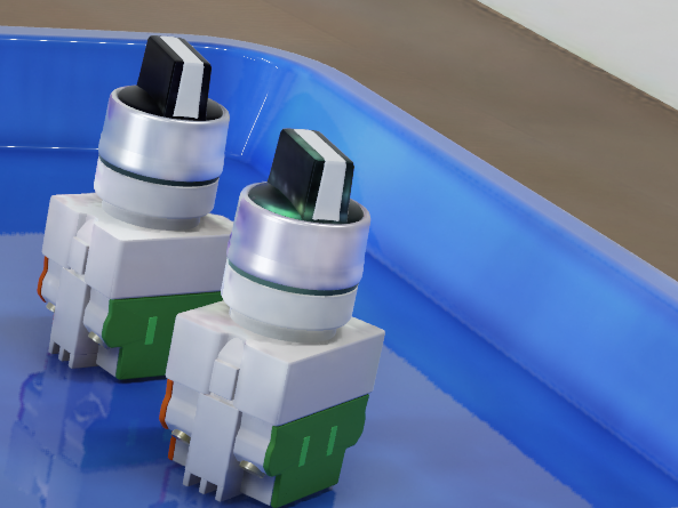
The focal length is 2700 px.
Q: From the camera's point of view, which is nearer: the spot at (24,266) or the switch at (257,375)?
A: the switch at (257,375)
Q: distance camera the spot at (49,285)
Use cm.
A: 62 centimetres
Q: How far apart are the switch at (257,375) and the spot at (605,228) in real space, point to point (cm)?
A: 28 centimetres
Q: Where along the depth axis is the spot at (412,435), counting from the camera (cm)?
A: 62 centimetres
